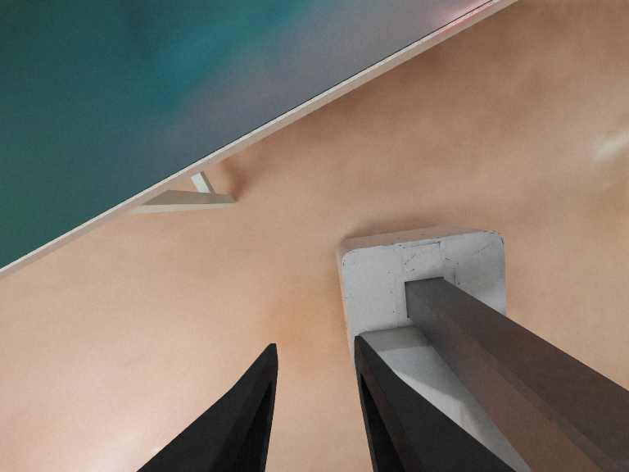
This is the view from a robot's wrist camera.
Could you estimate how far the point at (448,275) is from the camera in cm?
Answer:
69.0 cm
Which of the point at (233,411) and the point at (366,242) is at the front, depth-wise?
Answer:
the point at (233,411)
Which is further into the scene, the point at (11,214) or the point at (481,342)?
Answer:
the point at (481,342)
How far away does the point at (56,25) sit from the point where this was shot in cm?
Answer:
16.2 cm
